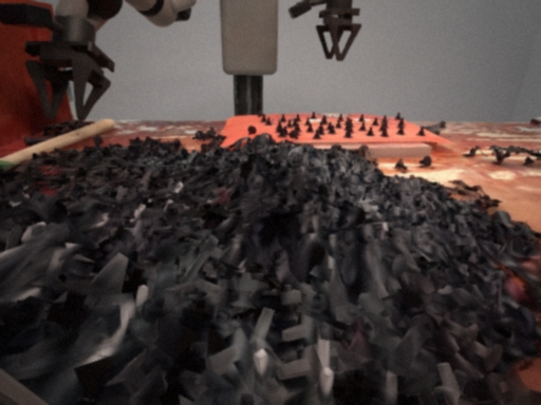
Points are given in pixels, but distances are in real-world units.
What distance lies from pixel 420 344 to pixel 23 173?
1.300 ft

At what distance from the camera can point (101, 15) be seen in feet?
1.72

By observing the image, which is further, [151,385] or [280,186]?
[280,186]

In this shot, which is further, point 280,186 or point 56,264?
point 280,186

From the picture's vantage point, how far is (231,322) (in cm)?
11.8

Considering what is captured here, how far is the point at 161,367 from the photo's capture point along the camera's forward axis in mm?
95

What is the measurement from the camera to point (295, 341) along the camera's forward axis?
5.18 inches

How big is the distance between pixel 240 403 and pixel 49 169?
32.3 centimetres

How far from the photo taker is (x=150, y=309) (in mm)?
114

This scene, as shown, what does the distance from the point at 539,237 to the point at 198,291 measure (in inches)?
10.57

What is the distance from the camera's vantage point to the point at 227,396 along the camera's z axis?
8.4cm

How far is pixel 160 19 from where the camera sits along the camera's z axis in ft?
2.33

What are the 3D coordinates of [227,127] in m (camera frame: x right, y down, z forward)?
(-0.076, -0.134, 0.600)

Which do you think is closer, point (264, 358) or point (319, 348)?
point (264, 358)

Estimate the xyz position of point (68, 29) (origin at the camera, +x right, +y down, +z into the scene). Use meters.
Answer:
(-0.289, -0.248, 0.484)

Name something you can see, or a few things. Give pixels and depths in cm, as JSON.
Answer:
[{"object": "hammer", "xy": [90, 132], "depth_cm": 55.4}]

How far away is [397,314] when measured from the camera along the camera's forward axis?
169 mm

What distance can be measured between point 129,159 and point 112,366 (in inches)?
12.01
